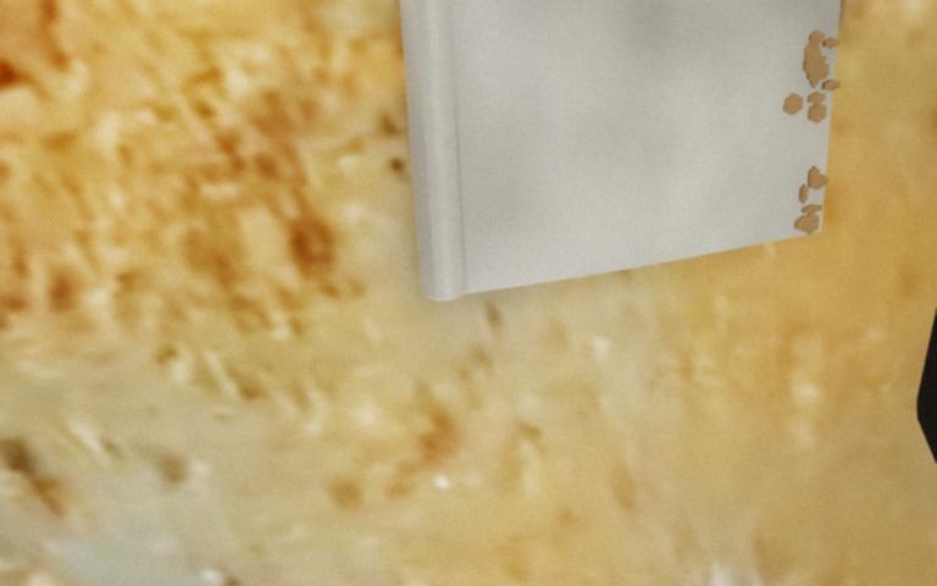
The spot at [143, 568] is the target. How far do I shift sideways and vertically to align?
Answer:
Left by 60 mm; down by 87 mm
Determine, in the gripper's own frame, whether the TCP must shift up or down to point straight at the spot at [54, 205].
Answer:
Down
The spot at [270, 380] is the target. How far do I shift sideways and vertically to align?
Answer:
Left by 34 mm; down by 49 mm
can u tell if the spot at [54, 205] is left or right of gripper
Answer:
Left
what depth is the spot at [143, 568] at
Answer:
Approx. 189 mm
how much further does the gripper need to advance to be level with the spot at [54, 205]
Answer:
Approx. 79 mm
